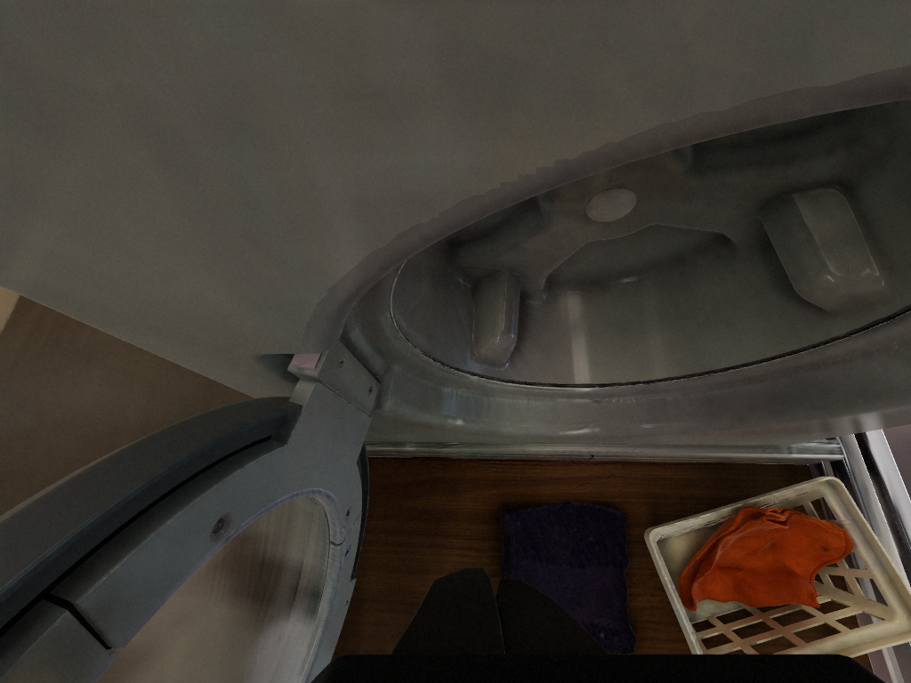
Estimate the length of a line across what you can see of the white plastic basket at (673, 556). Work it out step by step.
Actual span ≈ 15.5 cm
Edges: (676, 615), (886, 552)
Span in pixels = √((886 - 676)² + (615 - 552)²) = 219 px
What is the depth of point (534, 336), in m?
0.299
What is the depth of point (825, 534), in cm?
28.3
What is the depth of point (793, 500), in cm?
31.0
